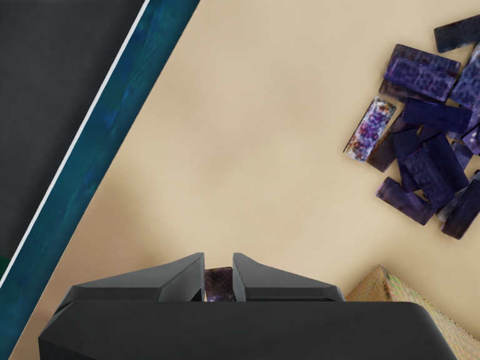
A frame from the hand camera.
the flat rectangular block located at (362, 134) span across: 1.0 cm
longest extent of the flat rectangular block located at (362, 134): 2.8 cm
